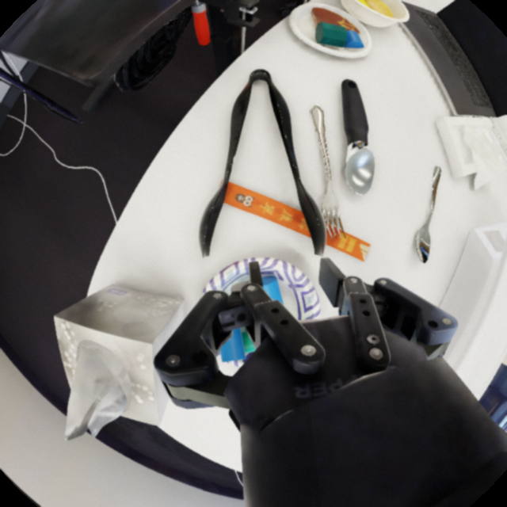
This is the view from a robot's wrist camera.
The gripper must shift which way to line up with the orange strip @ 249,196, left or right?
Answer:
left
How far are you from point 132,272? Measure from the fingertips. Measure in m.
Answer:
0.226
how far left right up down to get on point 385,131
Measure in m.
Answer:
0.187 right / 0.146 up
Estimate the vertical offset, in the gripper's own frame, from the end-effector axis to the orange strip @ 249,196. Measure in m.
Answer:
0.037 up
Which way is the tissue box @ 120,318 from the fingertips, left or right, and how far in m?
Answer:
0.160 left
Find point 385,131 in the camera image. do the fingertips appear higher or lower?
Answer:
lower
